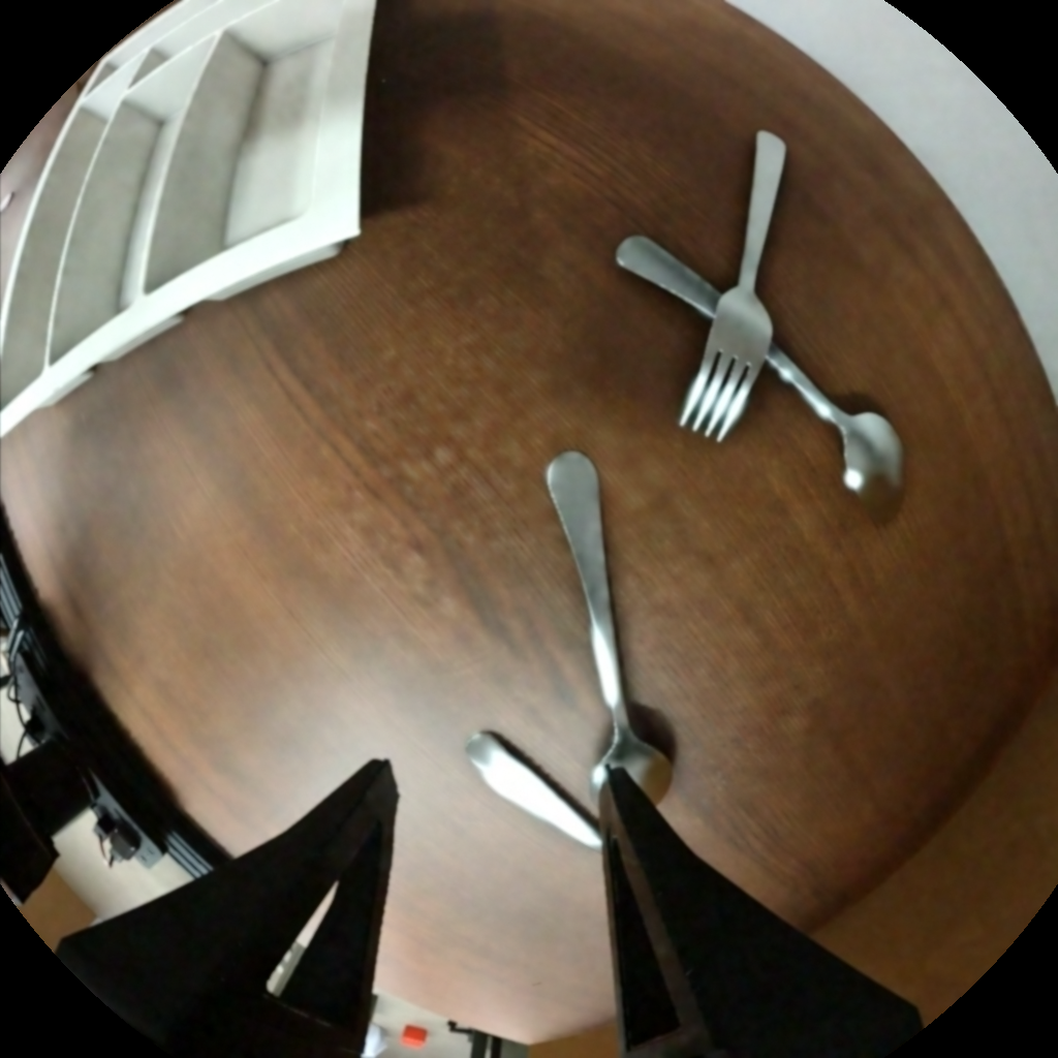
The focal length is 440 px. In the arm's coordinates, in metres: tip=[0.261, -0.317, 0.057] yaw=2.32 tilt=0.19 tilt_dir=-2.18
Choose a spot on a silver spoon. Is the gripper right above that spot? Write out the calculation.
Silver spoon: pixel (577, 491)
Where the gripper would land: (521, 634)
Gap right in the image: about 0.023 m
Gap up in the image: about 0.062 m
Image right, in the arm's axes = (cos(yaw), sin(yaw)) = (cos(2.32), sin(2.32)) = (-0.681, 0.732)
Image up, in the arm's axes = (-sin(yaw), cos(yaw)) = (-0.732, -0.681)
Move = gap right * image right + gap up * image up = 0.023 * (-0.681, 0.732) + 0.062 * (-0.732, -0.681) = (-0.061, -0.025) m
Goal = tip + move = (0.261, -0.317) + (-0.061, -0.025) = (0.200, -0.342) m
Length of the move = sqrt((-0.061)^2 + (-0.025)^2) = 0.066 m
Lined up (within 0.02 m)? 0.066 >= 0.02, so no
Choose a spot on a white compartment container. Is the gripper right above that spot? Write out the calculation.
White compartment container: pixel (208, 155)
Where the gripper would land: (521, 634)
Gap right in the image: about -0.177 m
Gap up in the image: about 0.262 m
Image right, in the arm's axes = (cos(yaw), sin(yaw)) = (cos(2.32), sin(2.32)) = (-0.681, 0.732)
Image up, in the arm's axes = (-sin(yaw), cos(yaw)) = (-0.732, -0.681)
Move = gap right * image right + gap up * image up = -0.177 * (-0.681, 0.732) + 0.262 * (-0.732, -0.681) = (-0.071, -0.308) m
Goal = tip + move = (0.261, -0.317) + (-0.071, -0.308) = (0.190, -0.625) m
Length of the move = sqrt((-0.071)^2 + (-0.308)^2) = 0.316 m
Lined up (within 0.02 m)? 0.316 >= 0.02, so no
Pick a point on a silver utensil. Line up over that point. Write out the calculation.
Silver utensil: pixel (502, 766)
Where the gripper would land: (521, 634)
Gap right in the image: about -0.010 m
Gap up in the image: about -0.068 m
Image right, in the arm's axes = (cos(yaw), sin(yaw)) = (cos(2.32), sin(2.32)) = (-0.681, 0.732)
Image up, in the arm's axes = (-sin(yaw), cos(yaw)) = (-0.732, -0.681)
Move = gap right * image right + gap up * image up = -0.010 * (-0.681, 0.732) + (-0.068) * (-0.732, -0.681) = (0.057, 0.039) m
Goal = tip + move = (0.261, -0.317) + (0.057, 0.039) = (0.318, -0.278) m
Length of the move = sqrt(0.057^2 + 0.039^2) = 0.069 m
Lined up before moving (within 0.02 m)? 0.069 >= 0.02, so no
